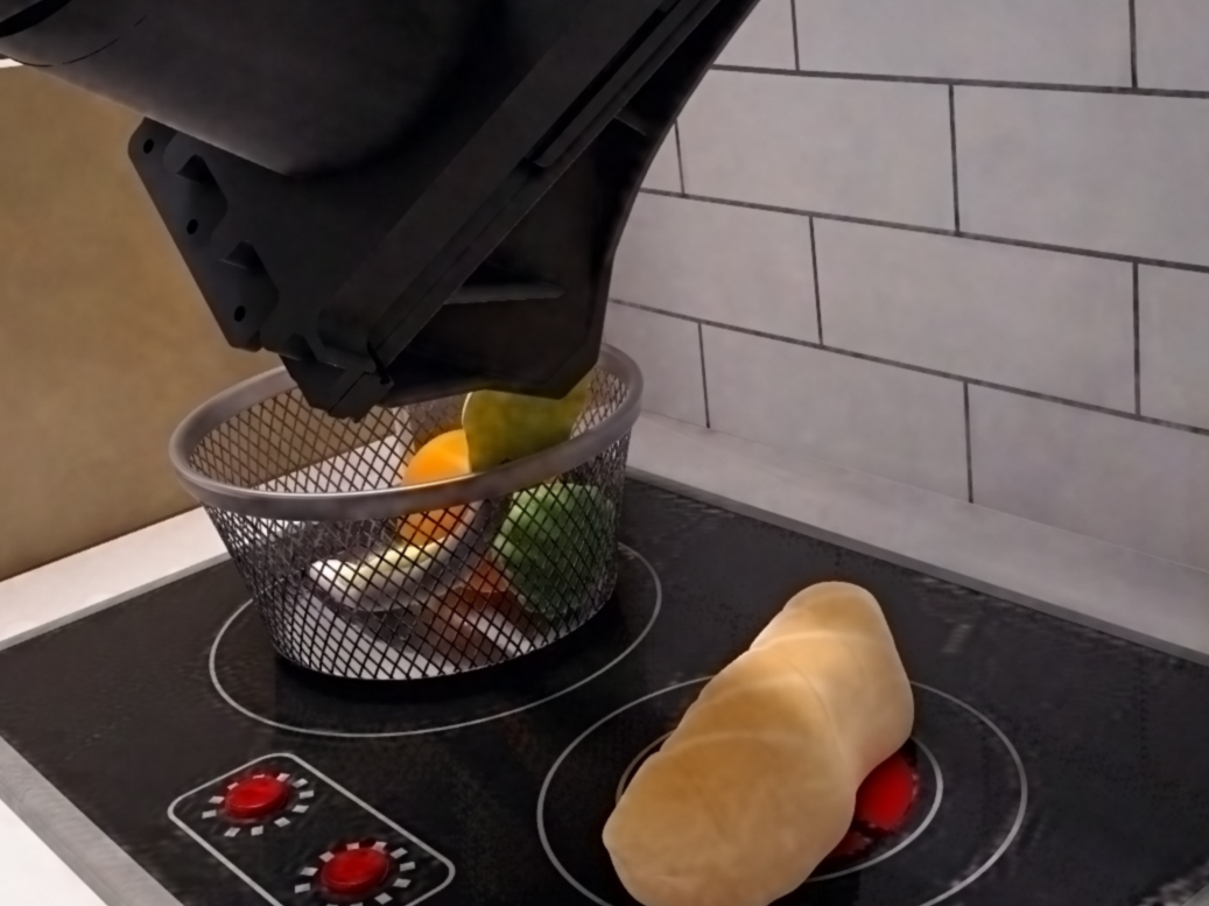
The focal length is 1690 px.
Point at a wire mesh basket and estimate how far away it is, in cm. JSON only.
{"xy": [378, 659], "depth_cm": 38.0}
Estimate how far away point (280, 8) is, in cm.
20.5
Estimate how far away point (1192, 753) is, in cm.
31.2
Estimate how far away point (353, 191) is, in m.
0.237
